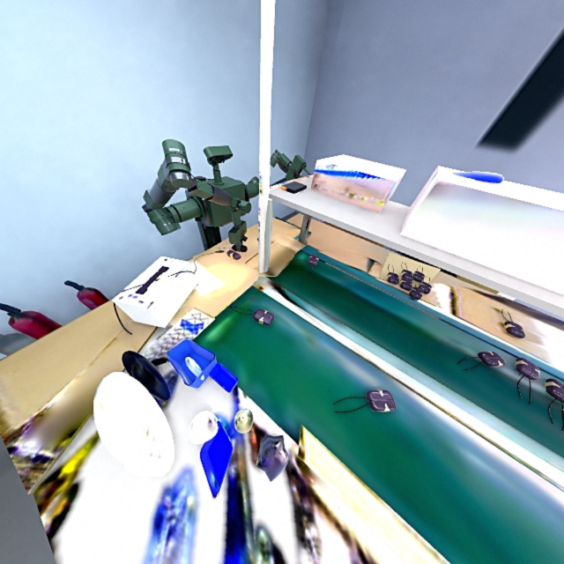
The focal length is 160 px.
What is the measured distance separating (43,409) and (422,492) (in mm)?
1167

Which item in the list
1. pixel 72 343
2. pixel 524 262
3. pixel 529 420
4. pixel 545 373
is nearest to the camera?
pixel 524 262

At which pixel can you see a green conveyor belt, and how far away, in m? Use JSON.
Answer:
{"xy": [439, 351], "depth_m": 0.831}

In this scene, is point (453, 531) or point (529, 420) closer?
point (453, 531)

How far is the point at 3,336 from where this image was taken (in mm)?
988

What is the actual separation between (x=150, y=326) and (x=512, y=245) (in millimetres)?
1228

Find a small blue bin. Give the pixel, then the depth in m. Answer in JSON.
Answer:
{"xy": [218, 372], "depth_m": 0.635}

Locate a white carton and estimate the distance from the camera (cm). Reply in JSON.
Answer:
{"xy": [447, 221], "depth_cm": 48.2}

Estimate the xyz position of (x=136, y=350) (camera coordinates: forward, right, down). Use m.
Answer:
(0.619, -0.553, 0.259)

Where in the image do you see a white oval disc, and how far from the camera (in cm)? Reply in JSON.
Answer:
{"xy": [127, 423], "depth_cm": 37.0}

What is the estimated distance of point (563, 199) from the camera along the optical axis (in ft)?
1.50

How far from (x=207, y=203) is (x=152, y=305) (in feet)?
2.03

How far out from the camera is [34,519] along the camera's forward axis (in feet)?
2.65

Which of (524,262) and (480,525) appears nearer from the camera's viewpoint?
(524,262)

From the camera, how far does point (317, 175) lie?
2.414ft

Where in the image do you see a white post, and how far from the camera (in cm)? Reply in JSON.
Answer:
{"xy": [270, 9], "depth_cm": 38.0}

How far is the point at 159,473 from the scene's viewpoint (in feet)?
1.33

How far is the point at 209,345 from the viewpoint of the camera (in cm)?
72.1

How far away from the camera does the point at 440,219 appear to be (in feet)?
1.60

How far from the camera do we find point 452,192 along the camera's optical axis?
0.45 m

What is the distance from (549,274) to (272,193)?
0.86 meters

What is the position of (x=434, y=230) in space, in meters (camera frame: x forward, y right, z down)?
(0.510, 0.475, -0.161)
